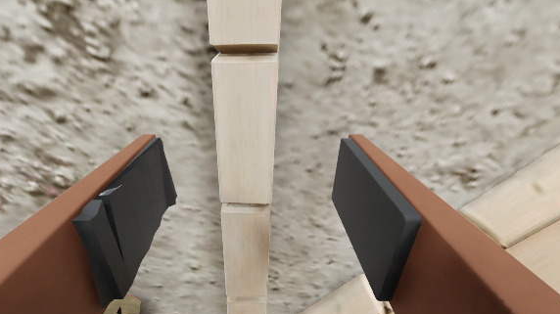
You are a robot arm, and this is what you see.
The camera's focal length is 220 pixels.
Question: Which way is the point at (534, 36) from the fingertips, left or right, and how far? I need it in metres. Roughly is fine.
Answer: 0.13 metres right.

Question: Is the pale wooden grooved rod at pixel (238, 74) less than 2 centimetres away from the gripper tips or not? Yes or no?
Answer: No.

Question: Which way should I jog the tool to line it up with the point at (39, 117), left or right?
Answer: Left.

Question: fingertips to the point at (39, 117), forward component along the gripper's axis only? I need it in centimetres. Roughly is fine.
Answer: Approximately 4 centimetres.

